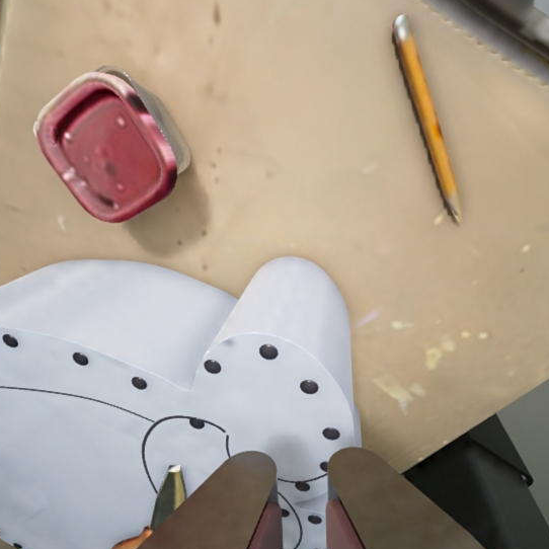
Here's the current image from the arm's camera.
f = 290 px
<question>Please report the distance between the lens and the orange pencil at [408, 47].</question>
<answer>about 14.9 cm</answer>
<question>Please report the distance between the lens and the red-lidded container at [116, 125].</question>
<answer>about 16.9 cm</answer>
<question>Please report the distance between the lens and the spot at [290, 209].</question>
<answer>about 21.1 cm</answer>
